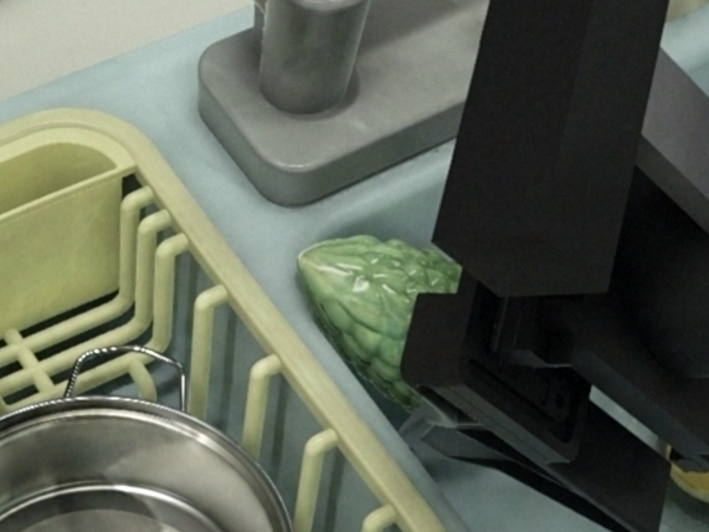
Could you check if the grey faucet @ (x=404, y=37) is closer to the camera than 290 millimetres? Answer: No.
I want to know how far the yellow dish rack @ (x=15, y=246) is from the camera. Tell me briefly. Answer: That's 591 millimetres.
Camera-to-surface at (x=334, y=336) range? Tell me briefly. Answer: 585 millimetres.
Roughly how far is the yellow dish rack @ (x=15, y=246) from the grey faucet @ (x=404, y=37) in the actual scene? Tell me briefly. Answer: approx 118 millimetres
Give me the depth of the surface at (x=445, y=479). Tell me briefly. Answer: 619 millimetres from the camera.
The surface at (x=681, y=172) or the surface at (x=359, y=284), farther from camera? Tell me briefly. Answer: I think the surface at (x=359, y=284).
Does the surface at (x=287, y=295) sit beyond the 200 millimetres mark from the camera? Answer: Yes.
